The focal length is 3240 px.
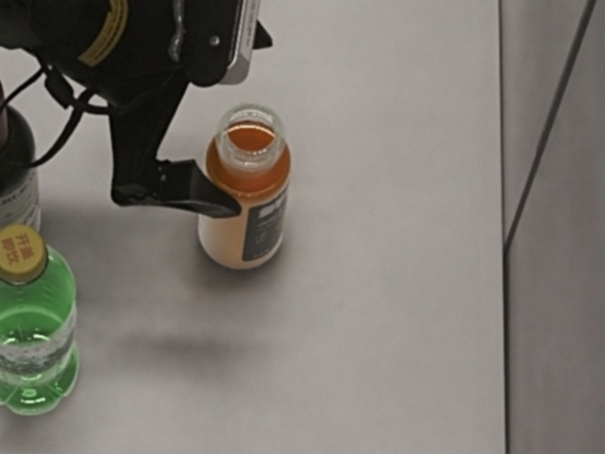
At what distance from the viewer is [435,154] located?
6.878ft

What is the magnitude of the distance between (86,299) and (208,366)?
0.292ft

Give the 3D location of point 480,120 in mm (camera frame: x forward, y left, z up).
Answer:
(2106, -115, 69)

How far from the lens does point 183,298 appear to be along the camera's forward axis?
80.93 inches

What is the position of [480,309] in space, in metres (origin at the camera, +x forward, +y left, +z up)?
(2.064, -0.113, -0.053)

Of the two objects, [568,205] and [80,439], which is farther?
[80,439]

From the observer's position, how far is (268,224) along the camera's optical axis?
1.99m

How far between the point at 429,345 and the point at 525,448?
0.13m

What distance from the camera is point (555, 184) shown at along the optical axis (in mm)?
1837

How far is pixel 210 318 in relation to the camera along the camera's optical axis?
2.05 metres

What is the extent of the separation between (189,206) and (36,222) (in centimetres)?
19.0

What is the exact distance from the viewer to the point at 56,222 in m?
2.07

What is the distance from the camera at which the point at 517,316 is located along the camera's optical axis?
201.8 centimetres

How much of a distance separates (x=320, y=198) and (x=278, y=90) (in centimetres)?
7.8

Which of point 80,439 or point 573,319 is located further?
point 80,439

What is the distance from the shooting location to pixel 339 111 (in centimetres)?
210.3
